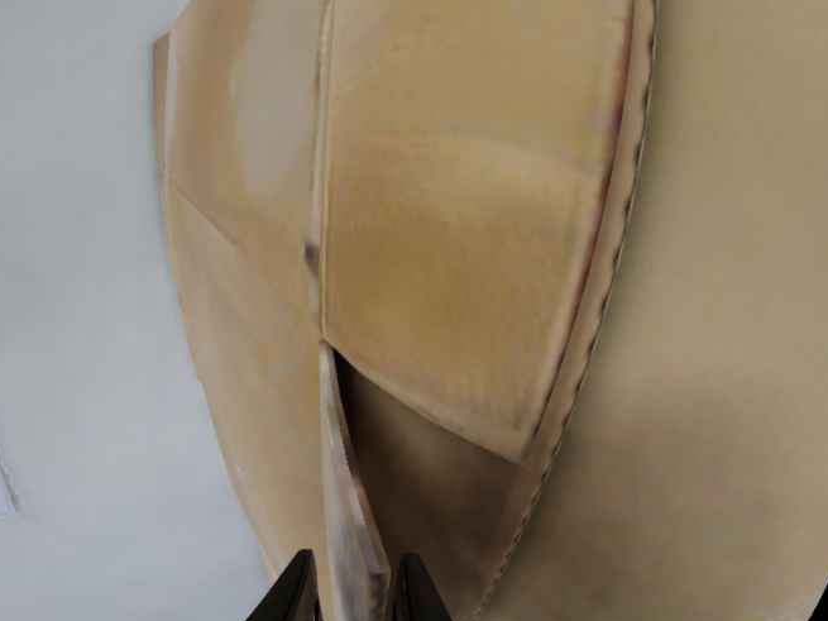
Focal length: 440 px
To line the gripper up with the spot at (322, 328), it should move 1 cm left and 5 cm up.
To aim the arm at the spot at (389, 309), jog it 1 cm right and 6 cm up.
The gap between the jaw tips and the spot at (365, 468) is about 4 cm.
